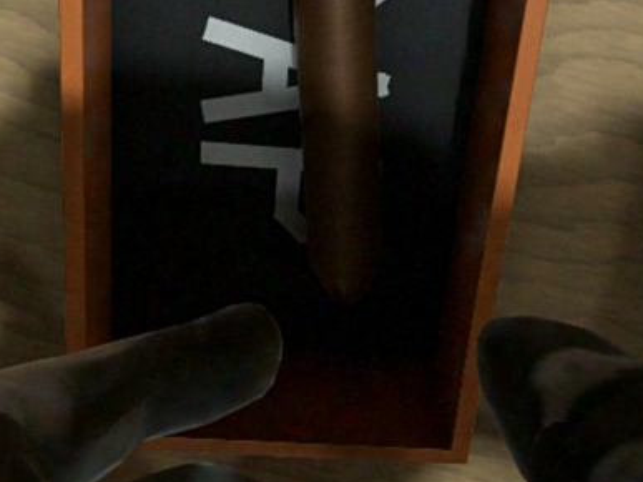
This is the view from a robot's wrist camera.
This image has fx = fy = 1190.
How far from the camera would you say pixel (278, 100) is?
Estimated at 186 mm.
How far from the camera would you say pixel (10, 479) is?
Estimated at 89 mm.
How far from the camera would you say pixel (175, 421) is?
Estimated at 126 mm.
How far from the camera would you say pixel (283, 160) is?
Estimated at 191 mm.
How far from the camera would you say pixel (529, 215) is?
Estimated at 201 mm.
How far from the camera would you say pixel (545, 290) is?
Estimated at 208 mm.
